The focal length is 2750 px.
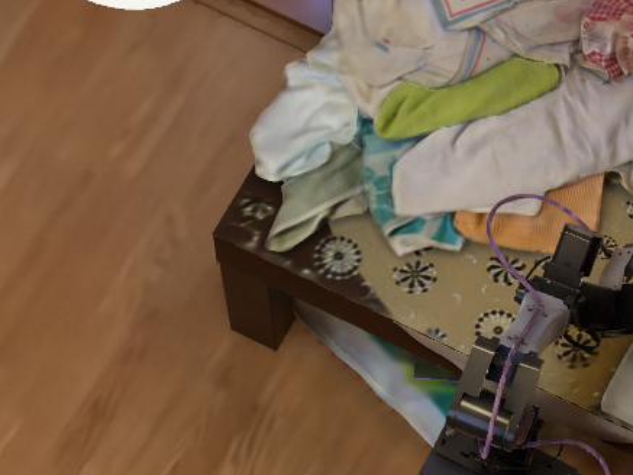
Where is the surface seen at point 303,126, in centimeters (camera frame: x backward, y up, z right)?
(-408.0, 16.5, -1.9)

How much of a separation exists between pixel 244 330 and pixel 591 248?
0.877 metres

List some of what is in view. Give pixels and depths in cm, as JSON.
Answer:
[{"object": "green towel", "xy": [455, 107], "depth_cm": 396.3}, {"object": "red checked cloth", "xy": [597, 48], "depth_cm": 404.6}, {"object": "large cream tea towel", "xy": [387, 20], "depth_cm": 399.7}, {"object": "white towel", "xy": [474, 165], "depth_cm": 400.7}, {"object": "crumpled pale cloth", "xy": [304, 119], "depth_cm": 408.7}]

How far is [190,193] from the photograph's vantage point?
4.598 metres

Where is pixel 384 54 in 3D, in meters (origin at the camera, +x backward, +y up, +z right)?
(-3.989, 0.266, 0.099)

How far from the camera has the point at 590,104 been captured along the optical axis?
4.031 meters

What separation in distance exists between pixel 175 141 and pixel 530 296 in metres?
1.135

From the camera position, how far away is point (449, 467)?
3909 mm

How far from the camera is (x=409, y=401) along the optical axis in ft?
14.062

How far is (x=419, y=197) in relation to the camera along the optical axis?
4.011m

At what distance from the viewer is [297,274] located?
4.039 meters

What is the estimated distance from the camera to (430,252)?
405.0 cm

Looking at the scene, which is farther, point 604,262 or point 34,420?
point 34,420

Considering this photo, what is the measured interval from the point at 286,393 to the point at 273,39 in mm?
649

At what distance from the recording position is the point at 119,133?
182.91 inches

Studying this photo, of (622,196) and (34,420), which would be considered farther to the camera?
(34,420)

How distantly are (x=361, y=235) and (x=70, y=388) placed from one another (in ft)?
2.163

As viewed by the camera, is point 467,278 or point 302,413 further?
point 302,413
